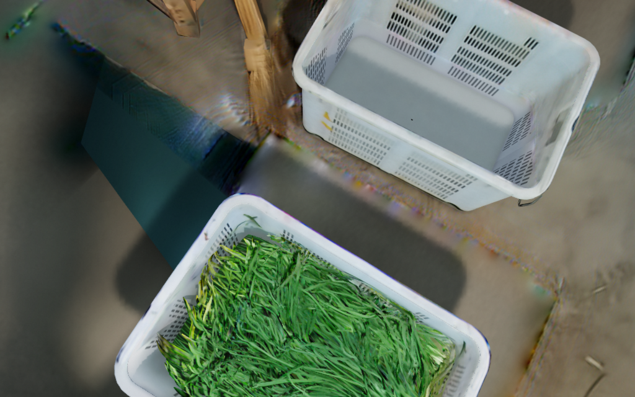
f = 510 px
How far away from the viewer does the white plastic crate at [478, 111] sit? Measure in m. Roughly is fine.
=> around 1.6 metres
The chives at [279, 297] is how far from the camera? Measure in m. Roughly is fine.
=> around 1.2 metres
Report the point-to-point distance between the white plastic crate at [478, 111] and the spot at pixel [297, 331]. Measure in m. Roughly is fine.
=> around 0.9 metres
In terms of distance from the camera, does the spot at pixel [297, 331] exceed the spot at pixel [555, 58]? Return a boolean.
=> false
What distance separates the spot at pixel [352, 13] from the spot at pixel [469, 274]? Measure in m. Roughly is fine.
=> around 0.8 metres
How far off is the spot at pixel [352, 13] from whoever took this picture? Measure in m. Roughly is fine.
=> around 1.5 metres
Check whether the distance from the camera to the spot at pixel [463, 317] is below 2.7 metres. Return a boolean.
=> true
